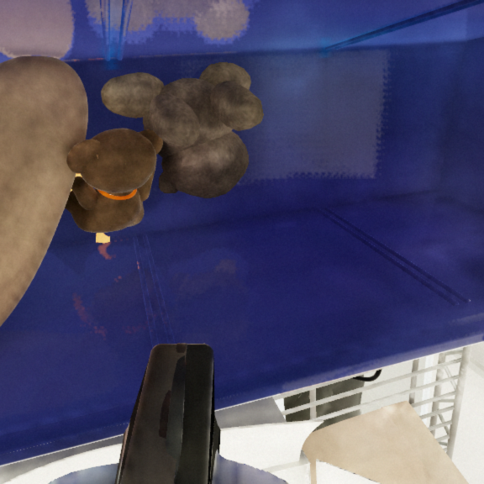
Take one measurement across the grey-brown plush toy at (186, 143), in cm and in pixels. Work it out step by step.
Physical span ≈ 5.6 cm
Edge pixels: (179, 79), (193, 195)
Span in the image = √((193 - 179)² + (195 - 79)²) = 117 px
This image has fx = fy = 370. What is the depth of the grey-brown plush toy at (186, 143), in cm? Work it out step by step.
Depth = focal length · physical span / span in the image = 370 · 5.6 / 117 = 17.7 cm
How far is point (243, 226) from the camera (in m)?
0.232
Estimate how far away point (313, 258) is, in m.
0.193
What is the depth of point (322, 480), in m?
0.138
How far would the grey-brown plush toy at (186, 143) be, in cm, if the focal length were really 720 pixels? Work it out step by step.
Depth = focal length · physical span / span in the image = 720 · 5.6 / 117 = 34.5 cm
